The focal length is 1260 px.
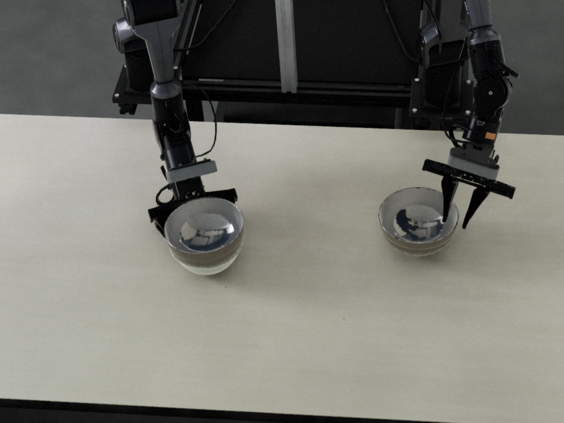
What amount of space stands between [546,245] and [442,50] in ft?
1.390

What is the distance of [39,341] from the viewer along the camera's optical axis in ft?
7.085

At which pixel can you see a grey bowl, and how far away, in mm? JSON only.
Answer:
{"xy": [216, 227], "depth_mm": 2264}

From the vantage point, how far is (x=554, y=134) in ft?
11.720

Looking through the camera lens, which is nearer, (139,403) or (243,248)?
(139,403)

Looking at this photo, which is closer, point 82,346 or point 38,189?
point 82,346

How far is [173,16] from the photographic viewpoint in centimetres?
220.8

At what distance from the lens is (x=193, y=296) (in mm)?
2211

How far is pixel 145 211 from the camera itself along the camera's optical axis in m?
2.370

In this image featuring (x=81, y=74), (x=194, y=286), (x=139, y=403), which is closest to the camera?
(x=139, y=403)

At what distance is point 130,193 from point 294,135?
347 millimetres

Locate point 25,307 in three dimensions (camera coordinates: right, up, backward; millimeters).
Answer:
(-450, -169, -2215)

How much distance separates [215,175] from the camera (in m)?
2.429

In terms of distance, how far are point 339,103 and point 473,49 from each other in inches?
20.39

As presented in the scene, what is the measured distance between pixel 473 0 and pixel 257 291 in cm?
62.5

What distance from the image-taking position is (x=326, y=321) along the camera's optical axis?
2154 mm

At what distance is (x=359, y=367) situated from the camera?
2.080m

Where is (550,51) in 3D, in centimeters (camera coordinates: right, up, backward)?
(82.1, 48.9, -383.8)
